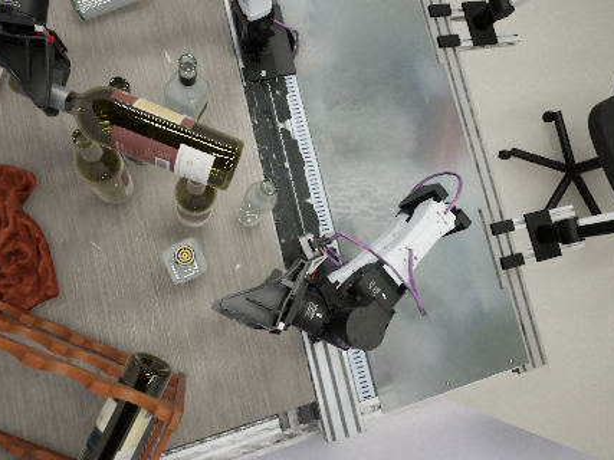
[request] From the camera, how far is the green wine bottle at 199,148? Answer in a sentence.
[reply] The green wine bottle at 199,148 has a depth from the camera of 19.9 inches.
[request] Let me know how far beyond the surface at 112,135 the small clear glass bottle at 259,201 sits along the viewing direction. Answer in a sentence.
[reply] The depth gap between the surface at 112,135 and the farther small clear glass bottle at 259,201 is 9.0 inches.
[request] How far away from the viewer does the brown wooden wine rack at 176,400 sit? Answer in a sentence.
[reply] The depth of the brown wooden wine rack at 176,400 is 24.7 inches.
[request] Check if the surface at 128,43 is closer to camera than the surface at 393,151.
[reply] Yes
